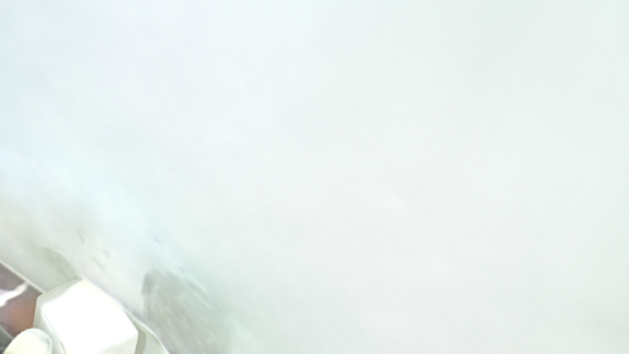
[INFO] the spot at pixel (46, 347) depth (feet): 9.1
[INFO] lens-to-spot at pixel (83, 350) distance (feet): 9.1
